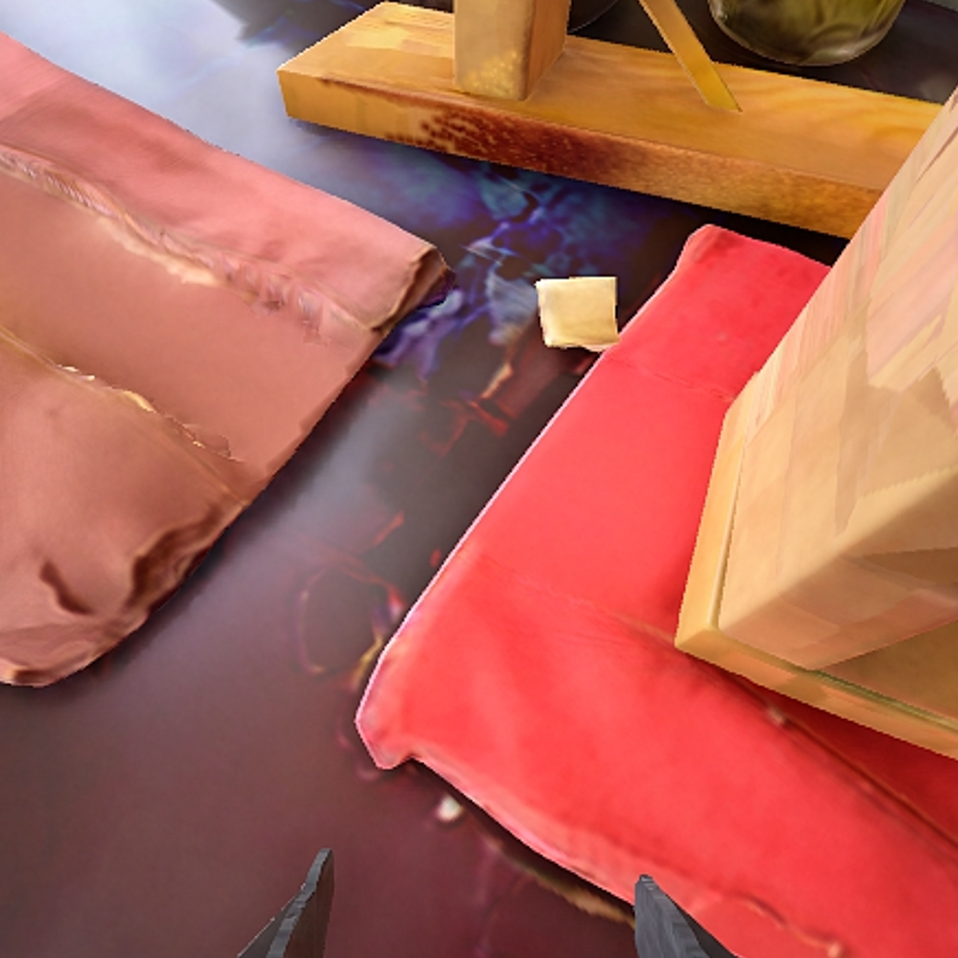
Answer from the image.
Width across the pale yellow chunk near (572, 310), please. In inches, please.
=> The pale yellow chunk near (572, 310): about 0.7 in.
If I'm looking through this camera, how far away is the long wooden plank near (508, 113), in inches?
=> Its depth is about 7.2 in.
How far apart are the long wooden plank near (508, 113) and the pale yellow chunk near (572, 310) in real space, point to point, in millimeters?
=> roughly 67 mm
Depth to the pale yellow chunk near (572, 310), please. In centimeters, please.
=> About 16.2 cm.
